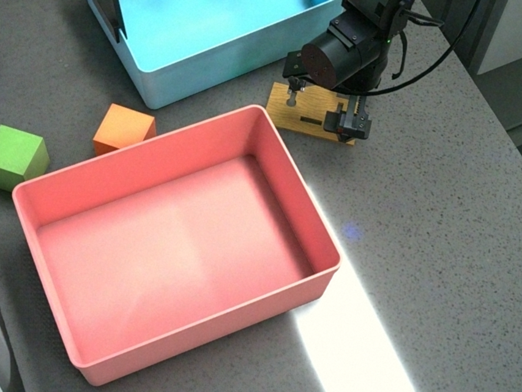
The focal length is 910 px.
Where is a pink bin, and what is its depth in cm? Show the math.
Location: (161, 225)
Edges: (44, 290), (309, 191)
Span in pixels = √((309 - 44)² + (290 - 191)²) = 283 px
Physical span ≈ 34.3 cm
Depth = focal length × physical span / span in pixels = 910 × 34.3 / 283 = 110.3 cm
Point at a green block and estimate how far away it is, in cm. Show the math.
Location: (30, 158)
Edges: (5, 190), (24, 131)
Span in pixels = √((24 - 5)² + (190 - 131)²) = 62 px
Physical span ≈ 8.4 cm
Depth = focal length × physical span / span in pixels = 910 × 8.4 / 62 = 123.3 cm
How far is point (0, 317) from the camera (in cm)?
114.3
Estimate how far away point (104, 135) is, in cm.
118.2
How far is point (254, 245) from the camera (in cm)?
117.4
